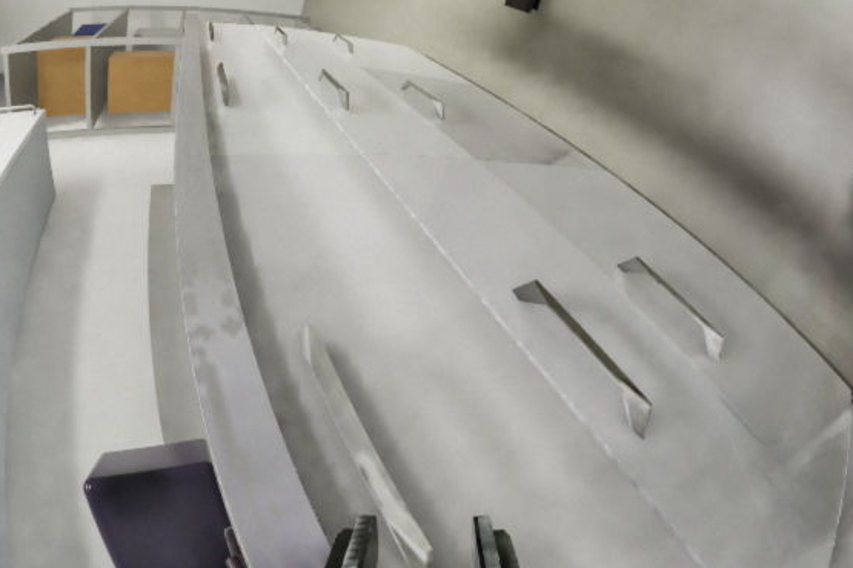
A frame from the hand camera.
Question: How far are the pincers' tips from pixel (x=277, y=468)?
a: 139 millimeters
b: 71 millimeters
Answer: b

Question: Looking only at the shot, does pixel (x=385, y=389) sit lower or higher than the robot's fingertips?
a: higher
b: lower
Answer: a

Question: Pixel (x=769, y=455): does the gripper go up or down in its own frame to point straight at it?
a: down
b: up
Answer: a

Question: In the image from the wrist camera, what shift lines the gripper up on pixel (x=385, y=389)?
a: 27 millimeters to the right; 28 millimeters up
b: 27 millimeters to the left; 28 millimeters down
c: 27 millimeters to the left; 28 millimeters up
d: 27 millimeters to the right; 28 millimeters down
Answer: c

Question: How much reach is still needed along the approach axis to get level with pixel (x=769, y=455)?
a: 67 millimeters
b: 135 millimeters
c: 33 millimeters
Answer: b

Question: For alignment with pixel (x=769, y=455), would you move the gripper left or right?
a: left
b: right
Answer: b

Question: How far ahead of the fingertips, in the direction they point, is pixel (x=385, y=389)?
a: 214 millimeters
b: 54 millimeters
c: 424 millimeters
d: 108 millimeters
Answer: d

